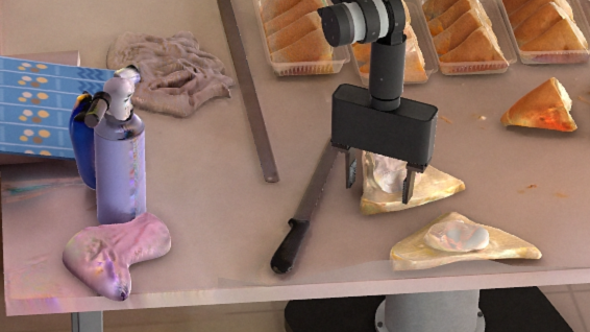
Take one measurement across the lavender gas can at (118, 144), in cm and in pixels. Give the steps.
Physical span ≈ 6.8 cm
Edge pixels: (94, 147), (144, 142)
Span in the image = √((144 - 94)² + (147 - 142)²) = 50 px
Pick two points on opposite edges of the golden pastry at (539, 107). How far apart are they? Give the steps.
Physical span ≈ 6.5 cm
Edge pixels: (538, 127), (542, 83)
Span in the image = √((542 - 538)² + (127 - 83)²) = 44 px
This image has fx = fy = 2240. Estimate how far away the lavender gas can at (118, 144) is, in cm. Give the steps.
Distance = focal length · physical span / span in the image = 2240 · 6.8 / 50 = 304.6 cm
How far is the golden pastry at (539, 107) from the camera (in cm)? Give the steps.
Distance = focal length · physical span / span in the image = 2240 · 6.5 / 44 = 330.9 cm
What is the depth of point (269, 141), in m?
3.306
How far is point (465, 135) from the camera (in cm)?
334.5
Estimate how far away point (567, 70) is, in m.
3.507
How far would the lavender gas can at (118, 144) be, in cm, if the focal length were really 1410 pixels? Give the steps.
Distance = focal length · physical span / span in the image = 1410 · 6.8 / 50 = 191.8 cm
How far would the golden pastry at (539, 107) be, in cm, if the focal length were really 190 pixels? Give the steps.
Distance = focal length · physical span / span in the image = 190 · 6.5 / 44 = 28.1 cm
